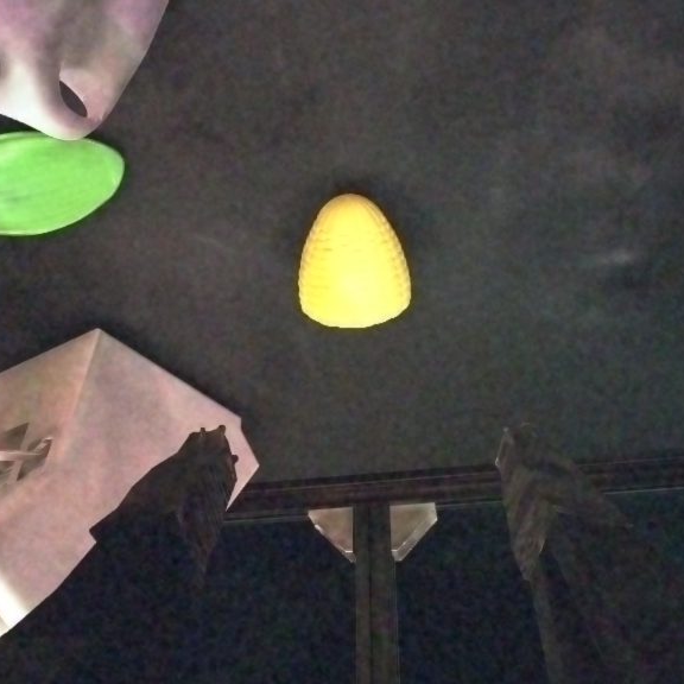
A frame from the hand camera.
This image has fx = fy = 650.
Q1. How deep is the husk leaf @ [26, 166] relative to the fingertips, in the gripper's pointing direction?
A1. Along where the gripper points, the separation between its tips and the husk leaf @ [26, 166] is 3.7 inches.

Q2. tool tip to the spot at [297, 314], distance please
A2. The gap between the jaw tips and the spot at [297, 314] is about 5.2 inches.

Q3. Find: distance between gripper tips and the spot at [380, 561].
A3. The distance separating the spot at [380, 561] from the fingertips is 9.3 inches.

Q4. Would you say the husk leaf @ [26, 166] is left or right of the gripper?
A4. Relative to the end effector, the husk leaf @ [26, 166] falls on the left.

